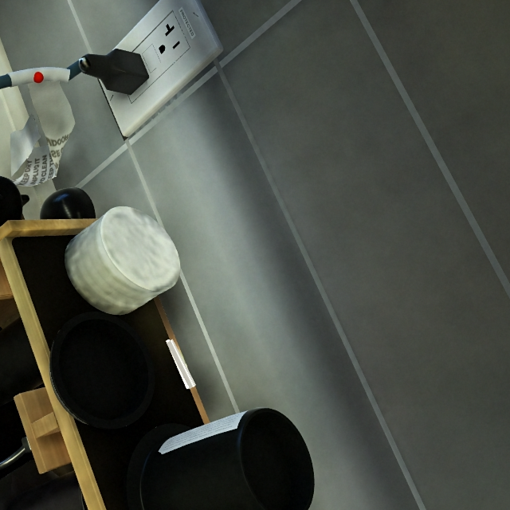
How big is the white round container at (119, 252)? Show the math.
Physical size ≈ 7.6 cm
Edge pixels: (79, 294), (164, 230)
Size in pixels = √((164 - 79)² + (294 - 230)²) = 106 px
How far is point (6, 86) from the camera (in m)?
0.461
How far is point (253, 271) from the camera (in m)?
0.483
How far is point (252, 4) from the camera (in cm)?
47.2
